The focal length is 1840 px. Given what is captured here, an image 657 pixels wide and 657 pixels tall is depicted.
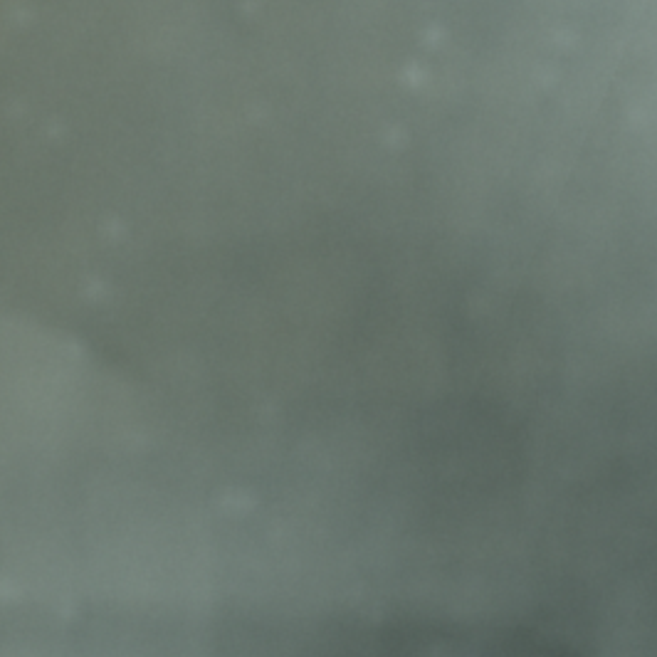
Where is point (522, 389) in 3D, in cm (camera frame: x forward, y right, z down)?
(11.6, 1.2, 0.4)

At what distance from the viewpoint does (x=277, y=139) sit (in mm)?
113

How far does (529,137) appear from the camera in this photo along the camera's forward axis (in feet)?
0.370

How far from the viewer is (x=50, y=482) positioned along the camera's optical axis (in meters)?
0.118

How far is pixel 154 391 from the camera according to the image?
117mm

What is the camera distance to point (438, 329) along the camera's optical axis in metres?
0.115

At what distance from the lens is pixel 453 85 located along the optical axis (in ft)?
0.369

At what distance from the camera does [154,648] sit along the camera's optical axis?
0.120 m

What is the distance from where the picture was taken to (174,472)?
0.117 meters

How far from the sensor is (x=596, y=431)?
0.116 metres

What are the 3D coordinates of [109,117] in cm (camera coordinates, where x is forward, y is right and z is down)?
(11.4, -1.3, -1.3)

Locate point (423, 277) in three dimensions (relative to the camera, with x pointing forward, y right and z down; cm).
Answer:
(11.5, 0.6, -0.3)

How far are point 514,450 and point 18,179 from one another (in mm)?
35
